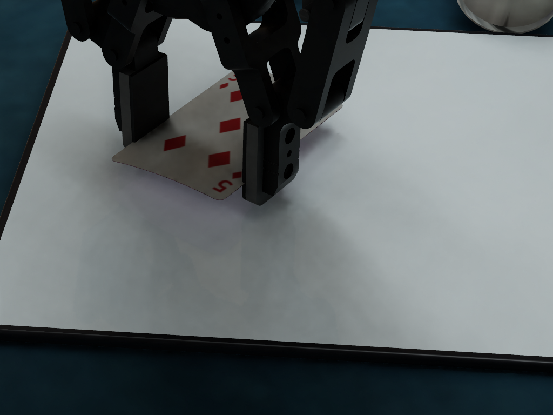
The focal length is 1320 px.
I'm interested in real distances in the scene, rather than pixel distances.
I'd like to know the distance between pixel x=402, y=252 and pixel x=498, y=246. ~1.5 in
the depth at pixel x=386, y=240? ~19.6 in
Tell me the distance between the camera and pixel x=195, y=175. ~19.8 in
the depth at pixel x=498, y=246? ~19.5 in
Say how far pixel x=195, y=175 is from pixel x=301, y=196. ~1.7 in
